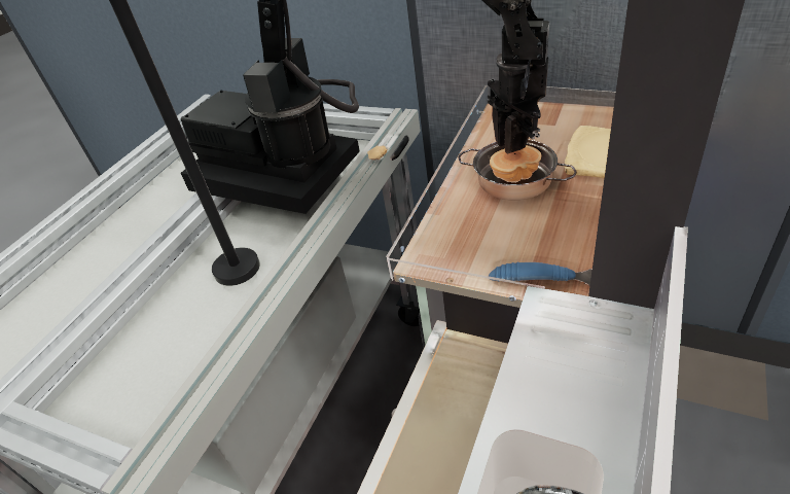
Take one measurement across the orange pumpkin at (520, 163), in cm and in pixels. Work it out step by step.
Actual span: about 5.7 cm
Edges: (491, 167), (539, 161)
Apparent span = sqrt((539 - 491)^2 + (167 - 161)^2) = 48 px
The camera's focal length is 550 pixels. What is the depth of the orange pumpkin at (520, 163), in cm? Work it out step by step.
Depth = focal length * actual span / apparent span = 550 * 5.7 / 48 = 65.3 cm
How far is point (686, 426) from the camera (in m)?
0.96
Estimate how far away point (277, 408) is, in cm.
79.7
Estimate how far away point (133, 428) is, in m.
0.55
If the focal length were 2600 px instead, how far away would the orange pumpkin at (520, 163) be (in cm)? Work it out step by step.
Depth = focal length * actual span / apparent span = 2600 * 5.7 / 48 = 308.8 cm
